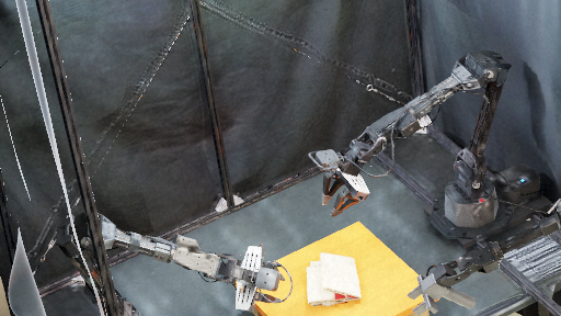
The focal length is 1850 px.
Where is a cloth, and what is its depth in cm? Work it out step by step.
Location: (328, 274)
Endpoints: (306, 280), (357, 276)
Size in pixels = √((357 - 306)² + (280 - 276)²) = 51 px
True size ≈ 12.0 cm
Distance from the camera = focal length · true size / size in pixels = 1850 · 12.0 / 51 = 435.3 cm
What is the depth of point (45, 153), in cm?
449.3
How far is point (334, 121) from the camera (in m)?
4.919
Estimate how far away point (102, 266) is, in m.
3.718
